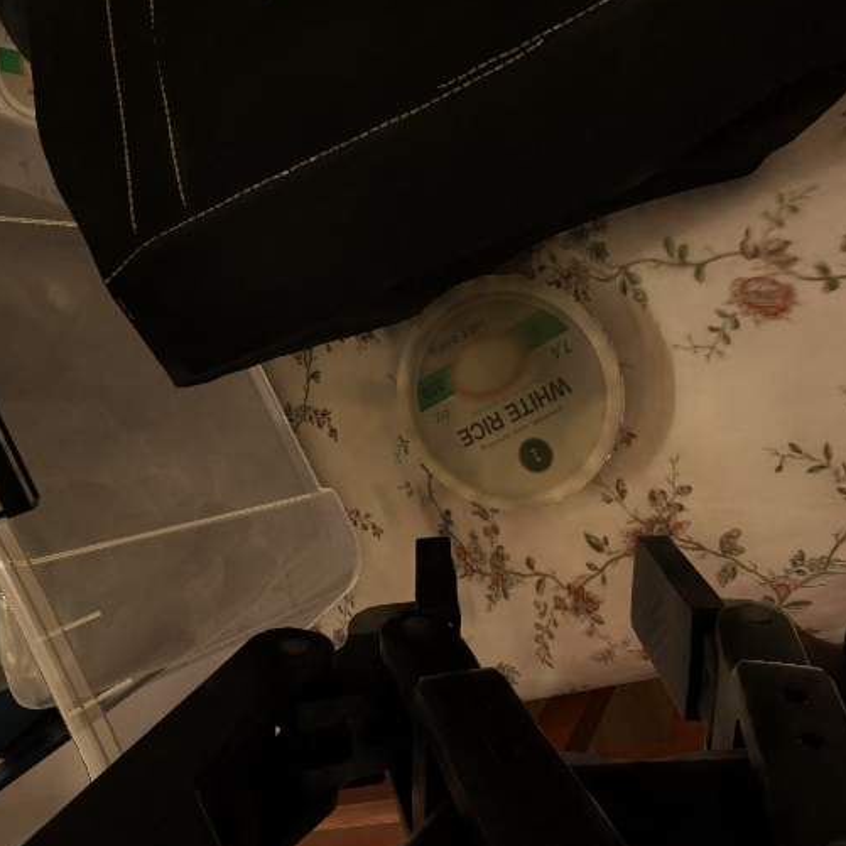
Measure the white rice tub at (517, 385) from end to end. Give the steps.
Real size ≈ 12.5 cm
Endpoints: (510, 273), (510, 509)
Size in pixels = 509 - 273 = 236 px
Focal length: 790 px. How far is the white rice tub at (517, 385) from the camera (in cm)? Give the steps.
Depth = focal length × real size / size in pixels = 790 × 12.5 / 236 = 41.8 cm
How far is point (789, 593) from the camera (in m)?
0.407
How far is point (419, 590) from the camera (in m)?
0.143
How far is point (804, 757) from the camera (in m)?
0.086
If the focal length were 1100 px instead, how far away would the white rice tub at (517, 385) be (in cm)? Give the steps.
Depth = focal length × real size / size in pixels = 1100 × 12.5 / 236 = 58.3 cm
